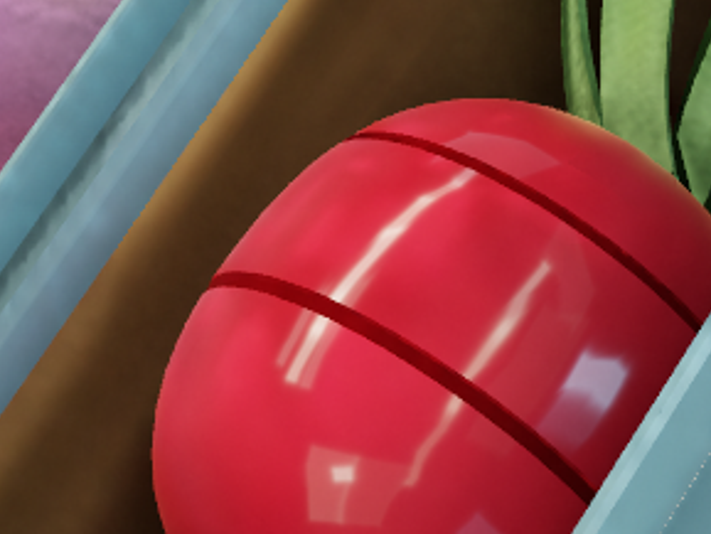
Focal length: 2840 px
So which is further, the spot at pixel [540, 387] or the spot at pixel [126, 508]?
the spot at pixel [126, 508]
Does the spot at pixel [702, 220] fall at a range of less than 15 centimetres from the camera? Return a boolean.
false
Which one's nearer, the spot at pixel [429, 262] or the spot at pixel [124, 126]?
the spot at pixel [429, 262]
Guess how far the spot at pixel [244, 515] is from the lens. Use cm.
~25.6 centimetres
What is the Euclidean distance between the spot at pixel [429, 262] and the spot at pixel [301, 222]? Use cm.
~1.6 centimetres
